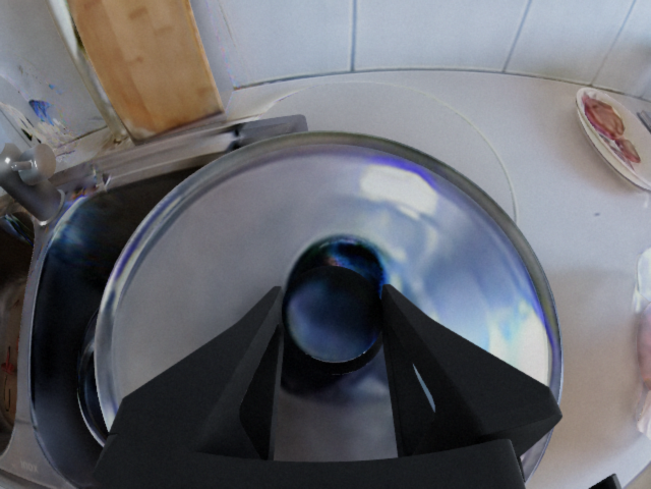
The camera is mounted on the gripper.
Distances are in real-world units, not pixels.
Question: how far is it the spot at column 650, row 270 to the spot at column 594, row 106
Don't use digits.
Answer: Thirty centimetres.

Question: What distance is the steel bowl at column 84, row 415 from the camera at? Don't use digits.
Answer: Twenty-three centimetres.

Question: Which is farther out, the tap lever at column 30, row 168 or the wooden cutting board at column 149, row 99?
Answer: The wooden cutting board.

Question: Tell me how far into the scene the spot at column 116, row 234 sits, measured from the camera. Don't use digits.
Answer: Thirty-six centimetres.

